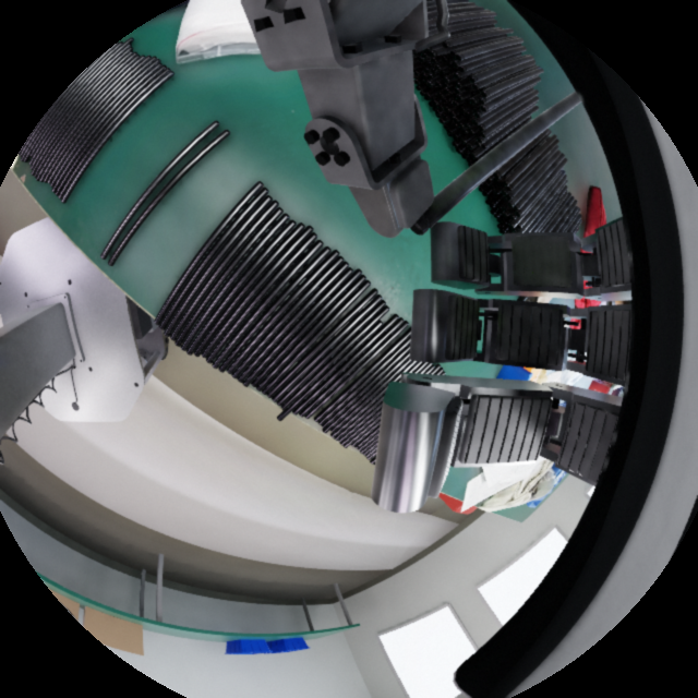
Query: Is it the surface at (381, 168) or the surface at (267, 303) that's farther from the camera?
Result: the surface at (267, 303)
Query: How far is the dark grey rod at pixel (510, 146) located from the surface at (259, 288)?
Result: 231mm
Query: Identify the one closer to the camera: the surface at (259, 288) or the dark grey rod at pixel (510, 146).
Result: the dark grey rod at pixel (510, 146)
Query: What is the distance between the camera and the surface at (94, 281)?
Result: 370mm
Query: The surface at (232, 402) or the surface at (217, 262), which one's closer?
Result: the surface at (217, 262)
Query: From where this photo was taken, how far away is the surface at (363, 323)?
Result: 294mm
